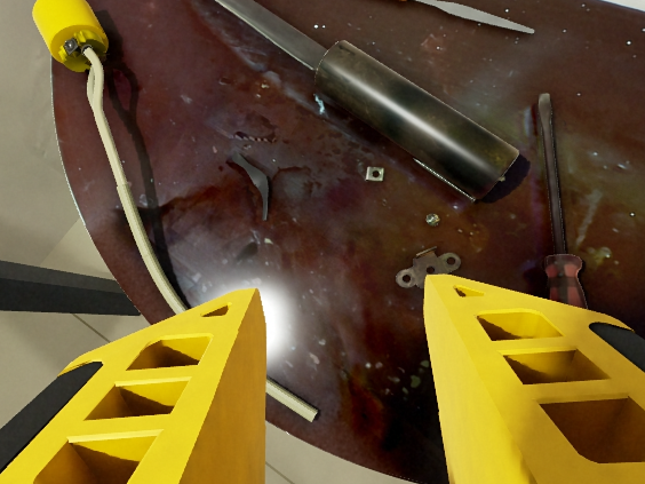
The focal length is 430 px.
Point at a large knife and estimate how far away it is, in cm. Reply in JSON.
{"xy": [491, 156], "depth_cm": 19.9}
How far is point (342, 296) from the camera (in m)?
0.22
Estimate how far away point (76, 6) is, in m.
0.24
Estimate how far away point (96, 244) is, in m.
0.24
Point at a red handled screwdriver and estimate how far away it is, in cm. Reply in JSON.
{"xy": [556, 271], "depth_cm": 20.0}
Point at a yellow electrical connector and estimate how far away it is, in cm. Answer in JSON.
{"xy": [52, 9], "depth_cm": 24.0}
